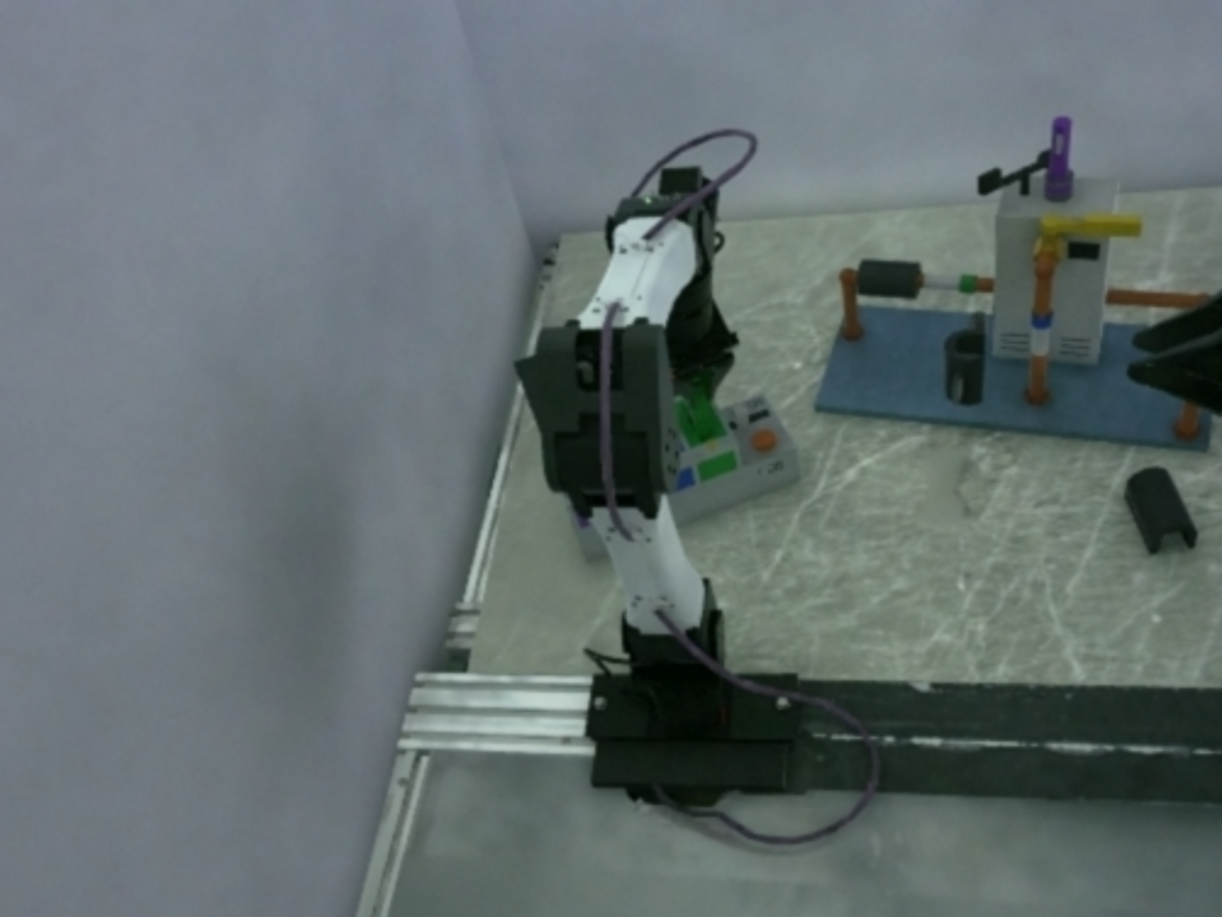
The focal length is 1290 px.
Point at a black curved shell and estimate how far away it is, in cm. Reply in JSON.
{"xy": [1167, 515], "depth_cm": 123.2}
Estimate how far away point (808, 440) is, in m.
1.45
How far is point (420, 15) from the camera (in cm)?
143.8
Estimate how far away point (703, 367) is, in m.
1.25
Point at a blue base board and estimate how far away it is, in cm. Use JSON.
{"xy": [1069, 393], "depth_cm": 139.2}
